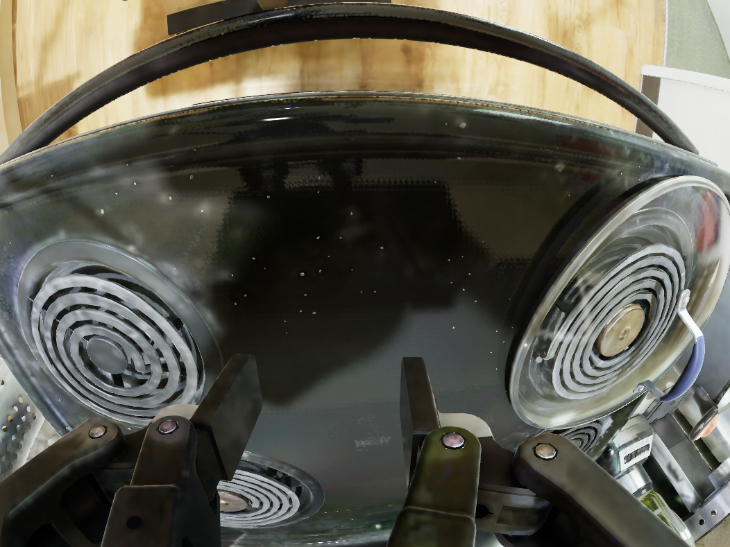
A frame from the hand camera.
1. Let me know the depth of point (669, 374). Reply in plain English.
Maybe 46.3 centimetres.
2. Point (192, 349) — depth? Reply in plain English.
23.6 centimetres, roughly.
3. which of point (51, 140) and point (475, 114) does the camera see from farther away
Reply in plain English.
Point (51, 140) is deeper.
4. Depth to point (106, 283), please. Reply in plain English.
Looks like 17.1 centimetres.
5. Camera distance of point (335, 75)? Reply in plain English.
Somewhere near 91.6 centimetres.
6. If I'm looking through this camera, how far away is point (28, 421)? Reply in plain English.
Approximately 23.6 centimetres.
